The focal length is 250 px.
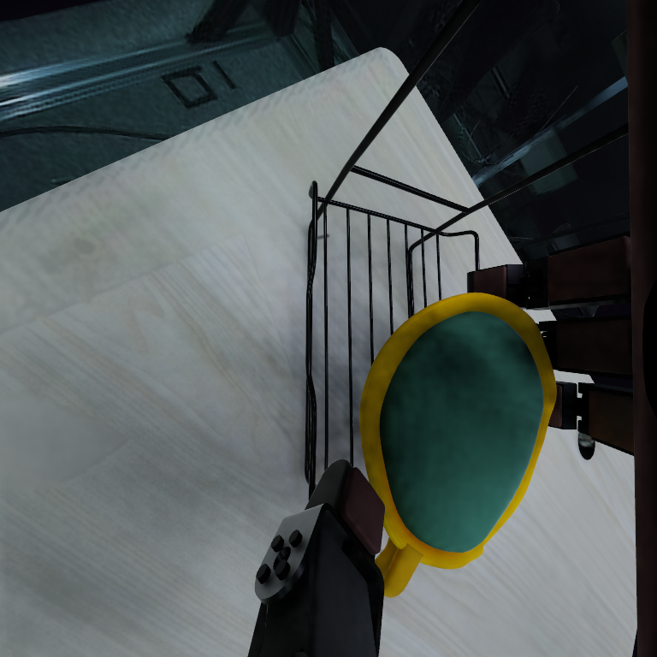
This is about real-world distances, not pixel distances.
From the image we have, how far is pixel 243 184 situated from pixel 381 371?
0.563 feet

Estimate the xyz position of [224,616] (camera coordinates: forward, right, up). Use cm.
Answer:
(15.4, -6.4, -17.7)

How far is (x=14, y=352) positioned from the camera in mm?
128

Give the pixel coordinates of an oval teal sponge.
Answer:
[494, 371]

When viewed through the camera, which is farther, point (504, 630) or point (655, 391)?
point (504, 630)

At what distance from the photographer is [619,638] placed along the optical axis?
13.22 inches

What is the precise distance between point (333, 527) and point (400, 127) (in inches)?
13.25

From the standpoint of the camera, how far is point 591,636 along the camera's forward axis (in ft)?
1.016

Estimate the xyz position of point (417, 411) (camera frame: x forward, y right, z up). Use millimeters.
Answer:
(104, 37, -34)

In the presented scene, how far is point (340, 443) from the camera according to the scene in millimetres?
197

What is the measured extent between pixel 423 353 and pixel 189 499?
163mm

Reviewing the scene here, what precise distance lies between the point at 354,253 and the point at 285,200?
0.233 feet

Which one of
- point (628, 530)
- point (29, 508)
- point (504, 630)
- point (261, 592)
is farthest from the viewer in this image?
point (628, 530)

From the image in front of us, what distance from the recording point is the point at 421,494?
3.99 inches

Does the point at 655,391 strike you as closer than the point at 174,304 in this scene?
Yes

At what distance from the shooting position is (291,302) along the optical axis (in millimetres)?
192

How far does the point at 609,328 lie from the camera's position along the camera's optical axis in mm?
113

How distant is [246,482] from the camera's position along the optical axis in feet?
0.546
